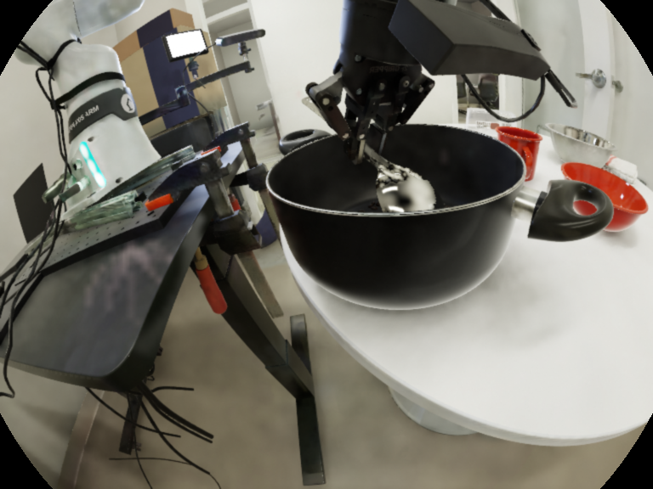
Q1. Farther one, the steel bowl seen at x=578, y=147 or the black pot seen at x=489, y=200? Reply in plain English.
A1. I'd go with the steel bowl.

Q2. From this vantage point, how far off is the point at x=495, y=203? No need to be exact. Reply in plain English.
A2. 5 inches, roughly.

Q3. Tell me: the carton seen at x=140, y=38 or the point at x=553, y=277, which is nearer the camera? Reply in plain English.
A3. It looks like the point at x=553, y=277 is nearer.

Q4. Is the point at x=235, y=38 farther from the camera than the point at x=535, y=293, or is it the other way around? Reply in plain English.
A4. That would be the point at x=235, y=38.

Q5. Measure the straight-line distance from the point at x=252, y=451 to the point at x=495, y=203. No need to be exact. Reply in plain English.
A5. My estimate is 39 inches.

